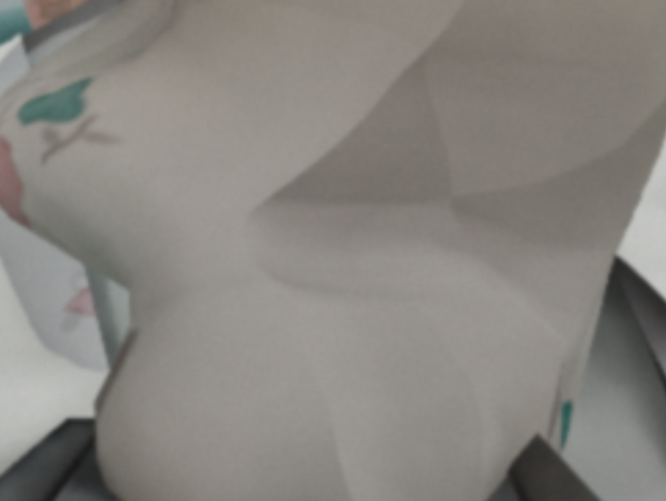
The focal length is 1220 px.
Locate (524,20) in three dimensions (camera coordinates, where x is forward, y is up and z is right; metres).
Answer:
(0.099, 0.019, 0.016)

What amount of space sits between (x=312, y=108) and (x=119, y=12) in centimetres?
4.0

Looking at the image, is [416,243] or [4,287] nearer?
[416,243]

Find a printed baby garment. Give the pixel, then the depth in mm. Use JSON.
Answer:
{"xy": [317, 249], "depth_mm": 107}

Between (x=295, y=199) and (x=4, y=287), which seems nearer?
(x=295, y=199)

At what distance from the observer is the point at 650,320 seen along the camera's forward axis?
1.053 feet

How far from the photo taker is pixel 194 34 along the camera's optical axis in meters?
0.107

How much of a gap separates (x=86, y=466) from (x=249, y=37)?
1.56 inches

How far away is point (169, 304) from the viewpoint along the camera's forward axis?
0.102 metres

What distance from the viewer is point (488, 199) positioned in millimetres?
113

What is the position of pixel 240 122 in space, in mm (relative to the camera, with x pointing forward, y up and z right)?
(103, 11, -8)

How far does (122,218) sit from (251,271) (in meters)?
0.015

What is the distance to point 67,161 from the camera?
110 mm

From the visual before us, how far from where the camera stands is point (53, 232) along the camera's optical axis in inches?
4.95

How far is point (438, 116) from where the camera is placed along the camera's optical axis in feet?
0.341

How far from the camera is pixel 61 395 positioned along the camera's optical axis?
291mm

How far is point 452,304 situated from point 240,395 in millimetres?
23
